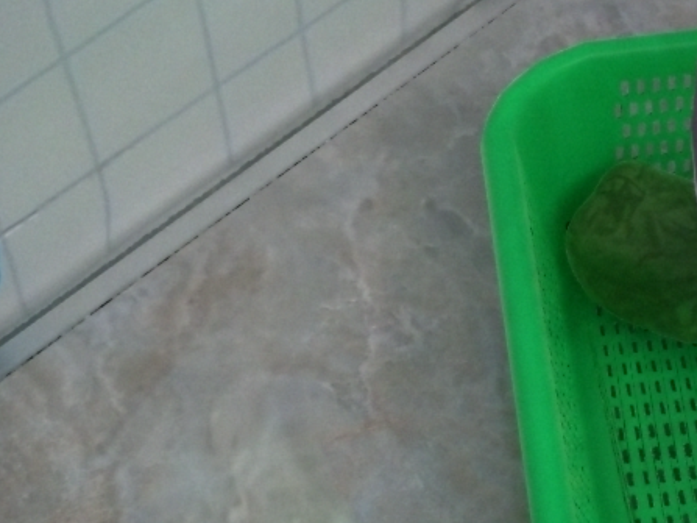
[request] Estimate depth: the green plastic basket at (562, 409). Report lengths in meters. Leave out the unit.
[reply] 0.652
[request] Please tell me the depth of pixel (155, 158) as seen from the camera. Report lengths in meters. Leave out the unit.
[reply] 0.851
[request] What's the depth of pixel (300, 116) in this frame? Report lengths in meters. Leave out the unit.
[reply] 0.915
[request] Say whether pixel (409, 46) sits closer to the lens than pixel (452, 281) does.
[reply] no
[request] How far is pixel (364, 355) from where the picture was taken? Report lengths in meters. Leave out the unit.
[reply] 0.775
[request] In this picture, how far from the camera is pixel (265, 94)? Report lengths in meters. Leave out the unit.
[reply] 0.884
[request] I'm wondering how far pixel (409, 46) is from the green plastic basket at (562, 409). Report lengths in meters. Leave out the unit.
[reply] 0.354
[request] What's the range from the camera to pixel (92, 53)? Report lengths in meters. Leave out the unit.
[reply] 0.780
